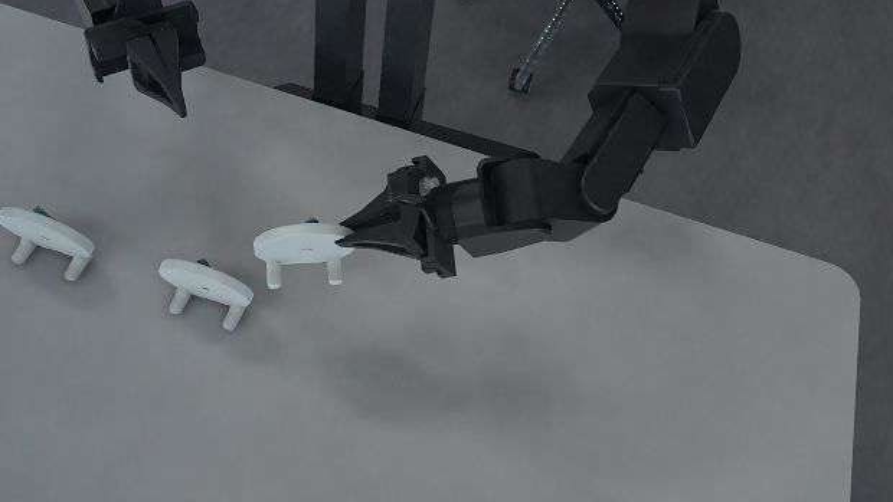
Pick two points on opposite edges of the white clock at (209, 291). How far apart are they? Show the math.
Real size ≈ 8.9 cm
Edges: (164, 278), (248, 303)
Size in the image = √((248 − 164)² + (303 − 278)²) = 88 px
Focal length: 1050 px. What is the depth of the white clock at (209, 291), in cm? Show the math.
Distance = focal length × real size / size in the image = 1050 × 8.9 / 88 = 106.2 cm
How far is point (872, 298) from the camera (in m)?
2.210
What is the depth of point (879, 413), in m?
2.021
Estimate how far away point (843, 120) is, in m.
2.571
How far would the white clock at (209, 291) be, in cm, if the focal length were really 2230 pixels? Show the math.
Distance = focal length × real size / size in the image = 2230 × 8.9 / 88 = 225.5 cm
